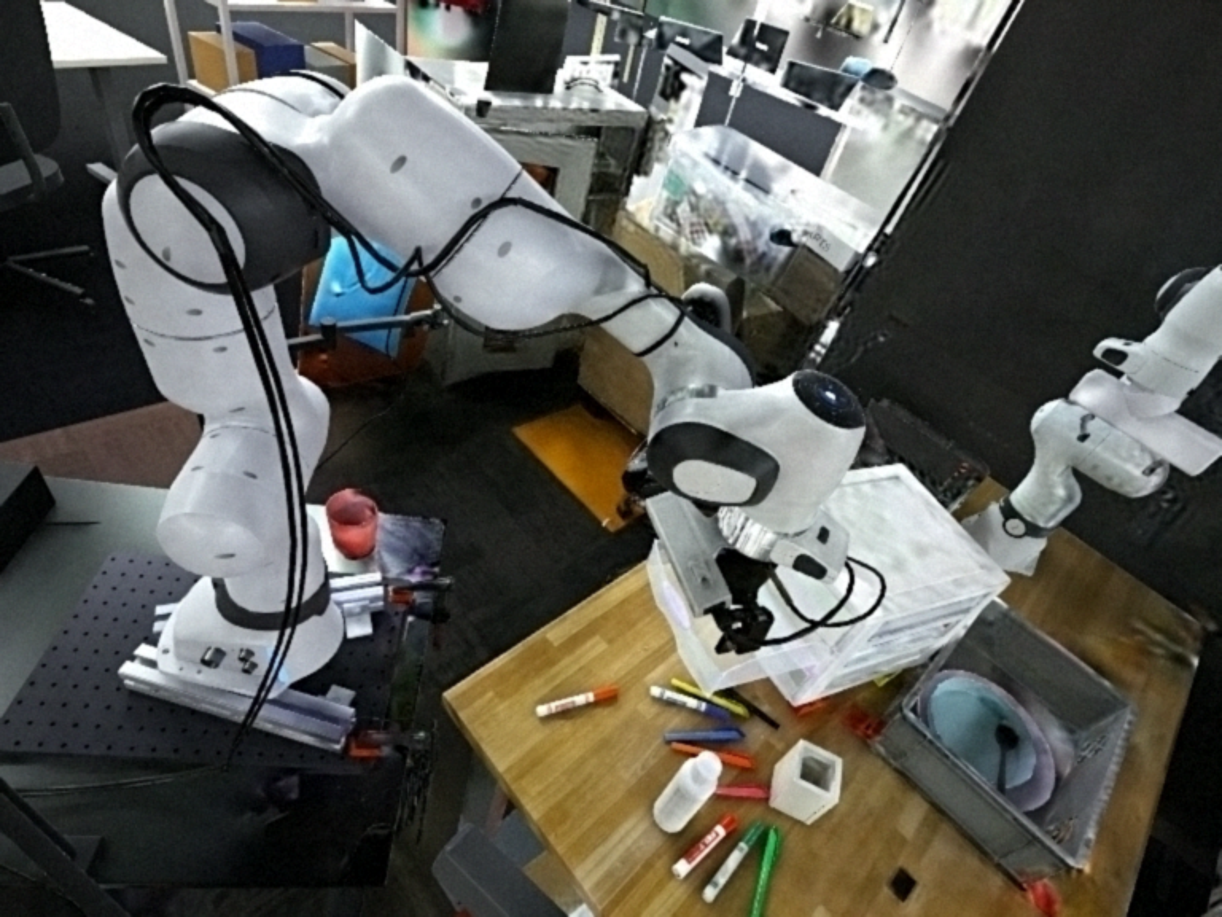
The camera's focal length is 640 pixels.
Input: Can you see whether the white bottle seen at (672, 817) or the red cup is farther from the camera?
Output: The red cup.
